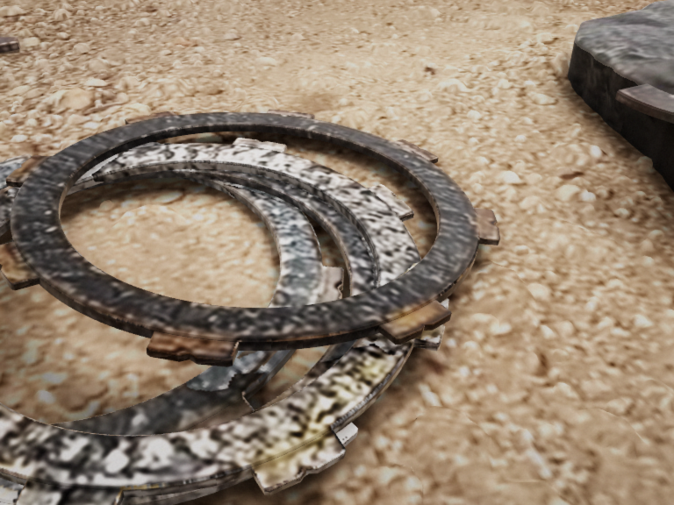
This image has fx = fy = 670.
(1) how far between the mottled clutch plate at x=359, y=374 and the broken clutch plate at x=635, y=100
Roughly is fine. Tell me briefly.
Solution: Around 0.12m.
(2) The mottled clutch plate at x=359, y=374 or the broken clutch plate at x=635, y=100: which one is farther away from the camera? Tell me briefly.
Solution: The broken clutch plate lies farther out.
(3) Which has the lower depth value, the surface at x=583, y=166 or the surface at x=284, y=314? Tell me briefly.
Solution: The surface at x=284, y=314 is closer to the camera.
(4) The surface at x=397, y=447 or the surface at x=561, y=43, which one's closer? Tell me briefly.
Solution: The surface at x=397, y=447 sits closer.
(5) Which one's further back, the surface at x=672, y=107 or the surface at x=491, y=449? Tell me briefly.
Solution: the surface at x=672, y=107
